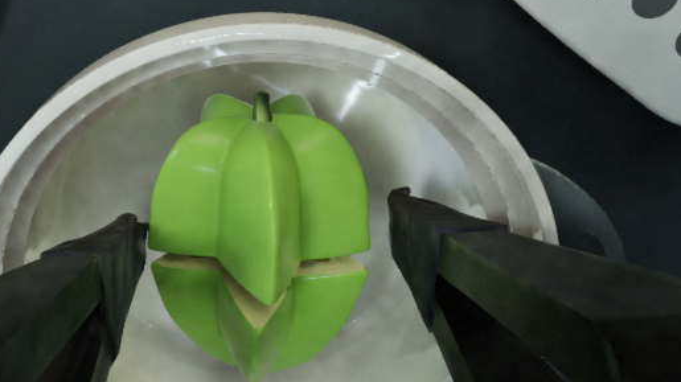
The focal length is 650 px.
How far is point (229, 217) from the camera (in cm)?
13.3
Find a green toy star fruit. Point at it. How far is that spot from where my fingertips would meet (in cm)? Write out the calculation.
Where the fingertips would meet: at (267, 218), depth ≈ 14.9 cm
Green toy star fruit: at (238, 206), depth ≈ 12.9 cm
Forward = object depth - fingertip depth = 12.9 - 14.9 = -2.0 cm
Right of the fingertips ≈ -0.6 cm
Down from the fingertips ≈ -0.4 cm
Straight-line distance = √(forward² + right² + down²) = √((-2.0)² + (-0.6)² + (-0.4)²) = 2.1 cm
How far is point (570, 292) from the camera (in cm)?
8.6
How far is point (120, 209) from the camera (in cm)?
17.2
